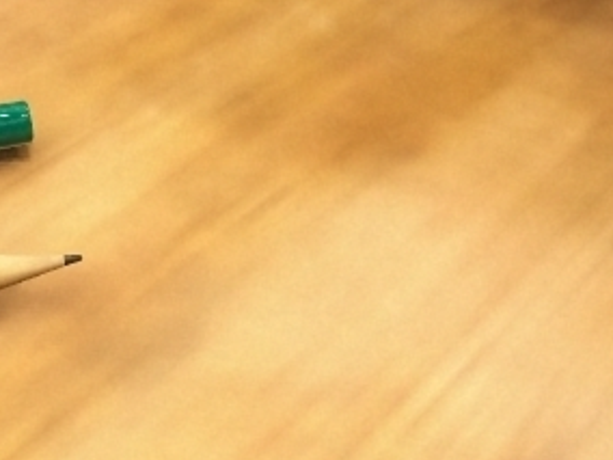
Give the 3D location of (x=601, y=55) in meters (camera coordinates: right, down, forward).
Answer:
(0.059, -0.035, 0.252)

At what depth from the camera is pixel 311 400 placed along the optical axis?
172mm

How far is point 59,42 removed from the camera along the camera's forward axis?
0.243 m

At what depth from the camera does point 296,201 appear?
0.680 feet

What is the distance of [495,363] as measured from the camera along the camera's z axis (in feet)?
0.593

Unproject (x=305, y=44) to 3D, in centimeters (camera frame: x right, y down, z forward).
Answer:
(-0.1, -3.9, 24.8)

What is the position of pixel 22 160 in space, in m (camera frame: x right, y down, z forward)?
(-0.052, -0.013, 0.210)

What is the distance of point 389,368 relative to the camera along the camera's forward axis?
17.8 cm

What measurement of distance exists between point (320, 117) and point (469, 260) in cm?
4.6

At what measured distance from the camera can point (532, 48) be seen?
25.2 centimetres

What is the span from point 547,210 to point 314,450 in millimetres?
70

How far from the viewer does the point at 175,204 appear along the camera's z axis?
0.670 ft

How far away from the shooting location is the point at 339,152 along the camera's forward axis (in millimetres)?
220

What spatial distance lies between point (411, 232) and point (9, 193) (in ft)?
0.230

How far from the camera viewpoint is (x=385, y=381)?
0.176m

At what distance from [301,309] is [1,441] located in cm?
5.3
